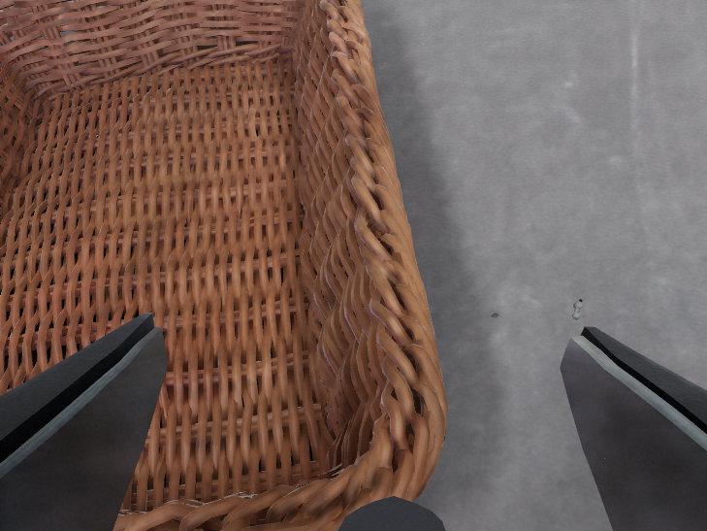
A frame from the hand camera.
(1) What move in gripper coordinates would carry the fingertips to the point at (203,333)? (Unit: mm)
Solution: Left by 58 mm / down by 62 mm / forward by 99 mm
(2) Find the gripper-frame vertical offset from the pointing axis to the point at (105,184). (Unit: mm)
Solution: Down by 33 mm
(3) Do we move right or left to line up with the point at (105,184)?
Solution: Left
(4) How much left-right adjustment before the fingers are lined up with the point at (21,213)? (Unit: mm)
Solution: Left by 145 mm
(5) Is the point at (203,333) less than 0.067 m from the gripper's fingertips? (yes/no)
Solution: No
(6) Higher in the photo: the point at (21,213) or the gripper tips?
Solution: The point at (21,213)
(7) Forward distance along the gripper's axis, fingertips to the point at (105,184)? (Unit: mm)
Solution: 173 mm
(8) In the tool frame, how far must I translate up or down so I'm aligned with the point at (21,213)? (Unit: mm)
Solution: Down by 43 mm
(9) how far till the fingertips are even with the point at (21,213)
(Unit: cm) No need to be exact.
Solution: 16 cm
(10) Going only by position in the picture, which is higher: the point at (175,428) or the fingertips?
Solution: The fingertips
